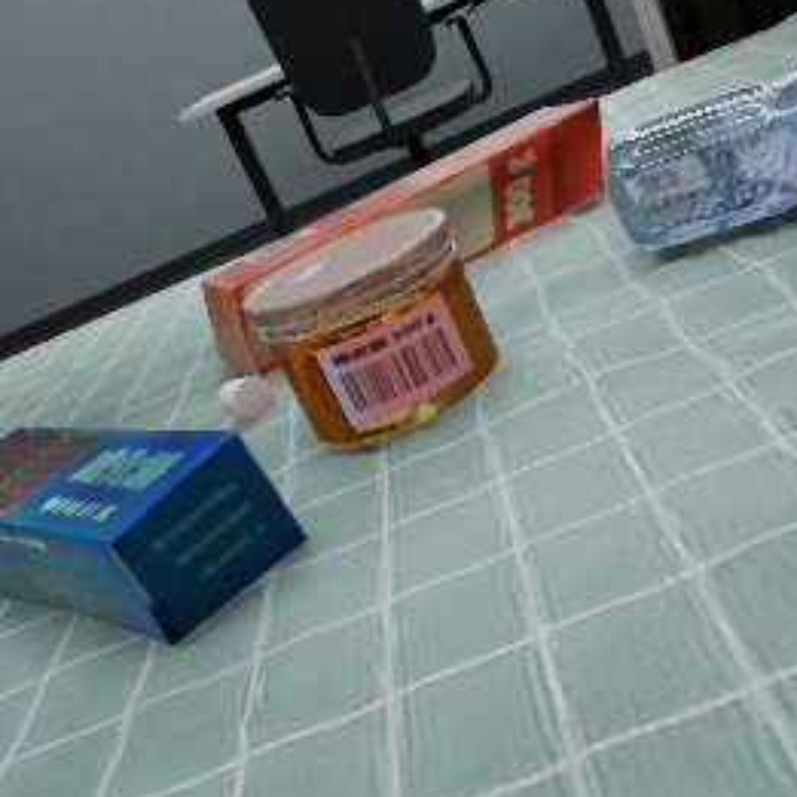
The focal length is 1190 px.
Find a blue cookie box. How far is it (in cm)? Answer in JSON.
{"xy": [151, 538], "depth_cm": 34.2}
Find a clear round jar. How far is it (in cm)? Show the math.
Location: (358, 401)
Edges: (301, 406), (485, 318)
Apparent size = sqrt((485 - 301)^2 + (406 - 318)^2) = 204 px
Physical size: about 7.6 cm
Depth = focal length * physical size / apparent size = 1190 * 7.6 / 204 = 44.3 cm
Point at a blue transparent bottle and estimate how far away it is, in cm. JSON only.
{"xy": [688, 200], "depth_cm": 47.6}
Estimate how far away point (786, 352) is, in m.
0.361
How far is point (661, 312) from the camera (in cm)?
44.1
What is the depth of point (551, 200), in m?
0.631
